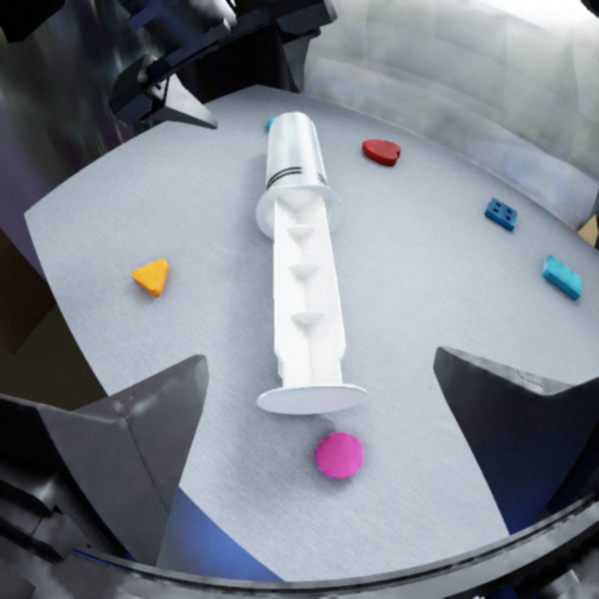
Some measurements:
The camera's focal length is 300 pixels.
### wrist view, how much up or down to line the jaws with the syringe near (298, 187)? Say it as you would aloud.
up by seventy-five millimetres

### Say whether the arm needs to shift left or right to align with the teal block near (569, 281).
right

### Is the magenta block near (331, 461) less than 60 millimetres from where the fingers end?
no

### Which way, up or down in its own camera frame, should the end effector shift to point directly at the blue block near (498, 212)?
up

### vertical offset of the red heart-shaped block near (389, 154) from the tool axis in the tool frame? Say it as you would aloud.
up by one hundred forty-three millimetres

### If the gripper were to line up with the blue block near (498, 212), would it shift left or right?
right

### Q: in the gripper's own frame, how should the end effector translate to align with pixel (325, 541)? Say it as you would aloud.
right by ten millimetres / down by one hundred sixty-three millimetres

